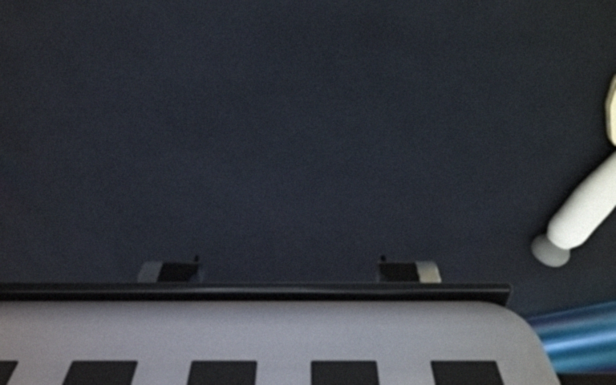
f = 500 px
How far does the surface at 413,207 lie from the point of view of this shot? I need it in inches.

12.1 inches

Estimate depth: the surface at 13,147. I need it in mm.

286 millimetres

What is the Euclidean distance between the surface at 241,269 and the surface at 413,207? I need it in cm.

12.4 centimetres

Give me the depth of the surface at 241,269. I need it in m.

0.343 metres

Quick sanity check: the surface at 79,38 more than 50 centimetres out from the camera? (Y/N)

N

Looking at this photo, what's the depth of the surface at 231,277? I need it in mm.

348 millimetres

